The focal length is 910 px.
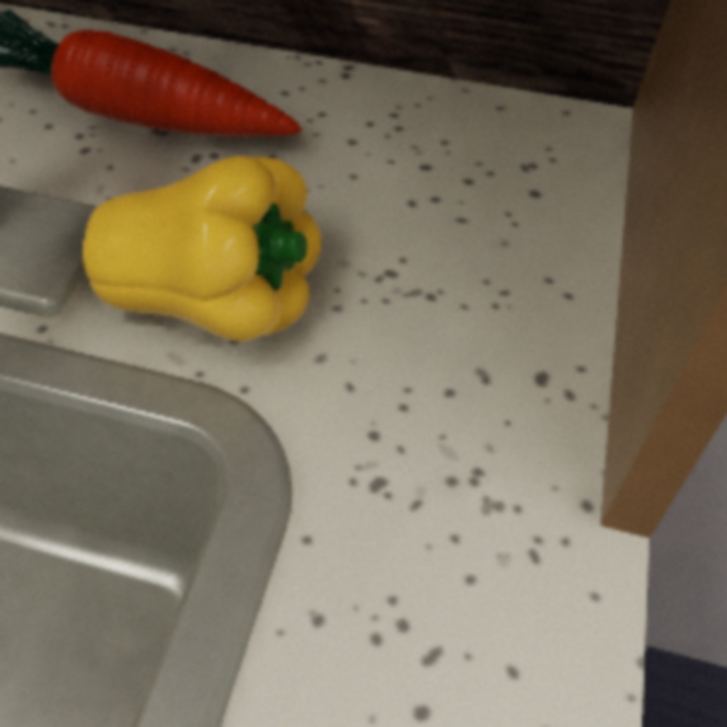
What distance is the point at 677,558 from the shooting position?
70.4 centimetres

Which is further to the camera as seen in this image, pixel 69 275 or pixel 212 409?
pixel 69 275

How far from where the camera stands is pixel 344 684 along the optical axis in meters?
0.207

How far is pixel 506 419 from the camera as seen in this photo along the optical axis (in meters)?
0.257

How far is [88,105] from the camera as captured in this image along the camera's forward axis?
31.8 centimetres

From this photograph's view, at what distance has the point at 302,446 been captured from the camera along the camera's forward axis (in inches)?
9.69

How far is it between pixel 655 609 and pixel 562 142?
21.06 inches

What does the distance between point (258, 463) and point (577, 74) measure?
20.6 cm

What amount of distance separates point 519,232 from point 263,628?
15.8 cm

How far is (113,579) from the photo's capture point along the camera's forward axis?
0.943ft

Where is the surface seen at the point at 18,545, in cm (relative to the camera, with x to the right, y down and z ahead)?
(-11.4, 6.0, 29.2)

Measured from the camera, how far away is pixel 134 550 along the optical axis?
0.289 metres

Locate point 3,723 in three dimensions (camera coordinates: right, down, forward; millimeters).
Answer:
(-104, 103, 258)

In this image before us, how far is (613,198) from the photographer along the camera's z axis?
319mm

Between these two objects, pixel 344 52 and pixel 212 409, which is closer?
pixel 212 409

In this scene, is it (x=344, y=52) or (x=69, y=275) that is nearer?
(x=69, y=275)

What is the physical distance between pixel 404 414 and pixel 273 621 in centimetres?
6.9
